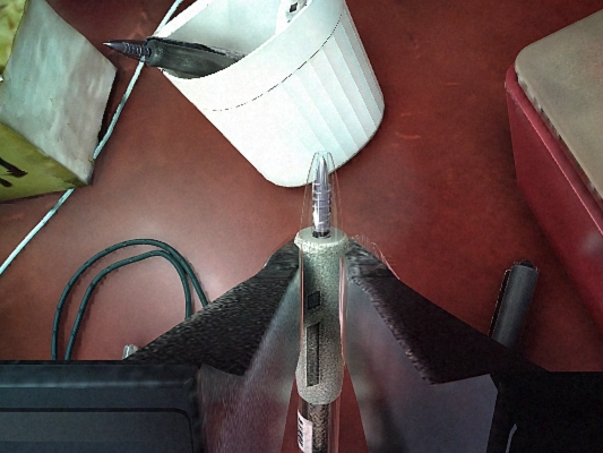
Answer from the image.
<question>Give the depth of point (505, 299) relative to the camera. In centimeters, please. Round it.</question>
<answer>23 cm</answer>
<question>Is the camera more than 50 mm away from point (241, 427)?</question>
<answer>Yes</answer>
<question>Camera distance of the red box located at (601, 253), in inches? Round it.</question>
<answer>7 in</answer>
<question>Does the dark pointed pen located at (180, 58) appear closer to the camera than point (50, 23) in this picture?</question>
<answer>Yes</answer>
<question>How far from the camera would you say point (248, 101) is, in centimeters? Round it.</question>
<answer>24 cm</answer>
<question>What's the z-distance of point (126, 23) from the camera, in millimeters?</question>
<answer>437 mm</answer>
